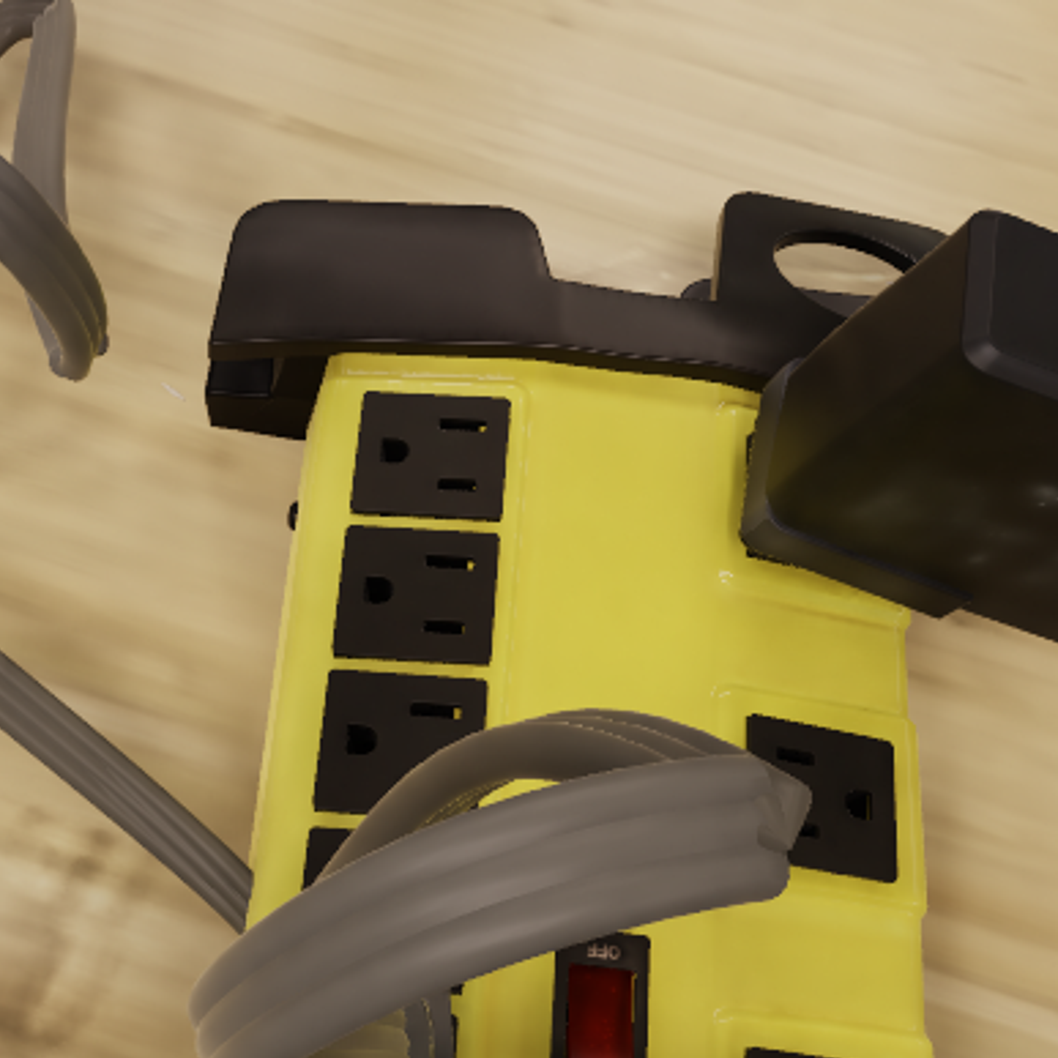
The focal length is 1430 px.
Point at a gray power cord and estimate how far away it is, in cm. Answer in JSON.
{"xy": [403, 930], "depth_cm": 8.9}
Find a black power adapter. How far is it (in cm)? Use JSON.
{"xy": [925, 452], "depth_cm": 21.8}
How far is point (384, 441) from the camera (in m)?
0.27
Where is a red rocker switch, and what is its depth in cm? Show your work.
Position in the image: (597, 1023)
Edges: (566, 1032), (633, 1032)
Size in pixels = 633 - 566 = 67 px
Physical size ≈ 1.1 cm
Depth = focal length · physical size / size in pixels = 1430 · 1.1 / 67 = 23.5 cm
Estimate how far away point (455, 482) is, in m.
0.26
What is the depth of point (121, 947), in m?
0.27
